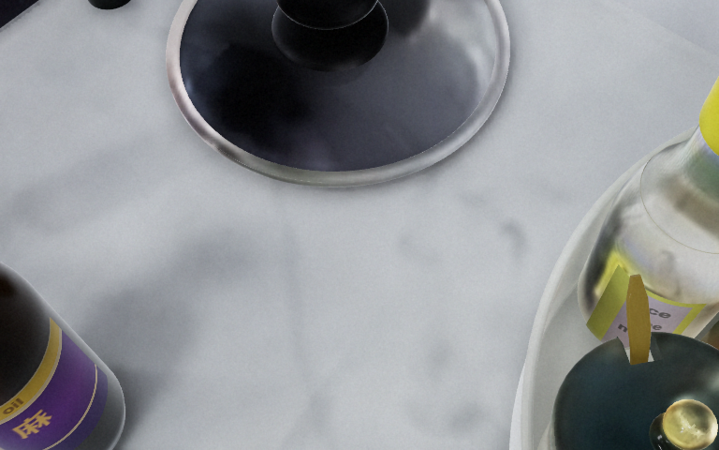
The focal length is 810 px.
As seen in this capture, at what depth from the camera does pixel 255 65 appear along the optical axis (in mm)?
439

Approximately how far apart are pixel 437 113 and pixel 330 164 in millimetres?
63

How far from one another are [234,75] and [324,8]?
66 millimetres

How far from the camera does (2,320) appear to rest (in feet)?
0.84

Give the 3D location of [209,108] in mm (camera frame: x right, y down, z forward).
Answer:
(-81, -63, 437)

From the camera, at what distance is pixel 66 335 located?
298mm

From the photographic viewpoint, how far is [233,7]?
464 mm

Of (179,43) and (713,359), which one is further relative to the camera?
(179,43)

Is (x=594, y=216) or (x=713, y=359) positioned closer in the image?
(x=713, y=359)

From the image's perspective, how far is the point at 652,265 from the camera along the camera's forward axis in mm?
286

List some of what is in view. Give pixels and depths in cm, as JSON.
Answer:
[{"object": "seasoning spoon", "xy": [635, 332], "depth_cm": 26.8}]

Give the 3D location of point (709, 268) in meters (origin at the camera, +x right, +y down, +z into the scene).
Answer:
(0.119, 0.015, 0.276)

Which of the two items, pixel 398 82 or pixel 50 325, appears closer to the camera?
pixel 50 325

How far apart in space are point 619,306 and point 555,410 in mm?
72

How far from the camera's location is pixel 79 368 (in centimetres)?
30.7

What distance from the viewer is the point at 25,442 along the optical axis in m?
0.30

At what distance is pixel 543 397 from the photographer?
343 mm

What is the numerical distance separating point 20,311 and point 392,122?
0.22 meters
